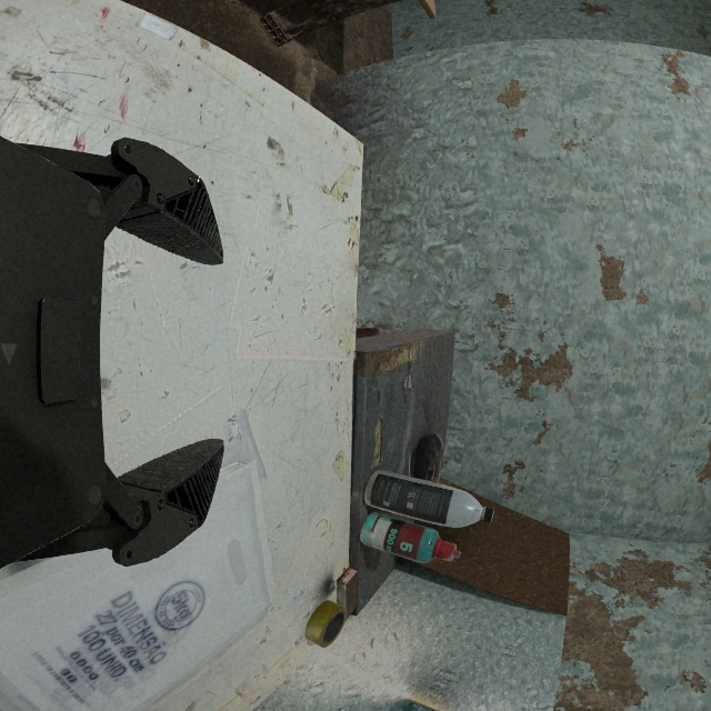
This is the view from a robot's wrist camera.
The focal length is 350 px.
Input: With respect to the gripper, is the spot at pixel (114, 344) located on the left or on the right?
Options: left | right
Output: left
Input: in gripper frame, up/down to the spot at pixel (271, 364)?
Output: Down 19 mm
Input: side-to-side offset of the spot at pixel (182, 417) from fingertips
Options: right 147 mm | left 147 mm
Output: left 147 mm
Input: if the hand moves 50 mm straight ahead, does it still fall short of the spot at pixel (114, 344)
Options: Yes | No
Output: Yes
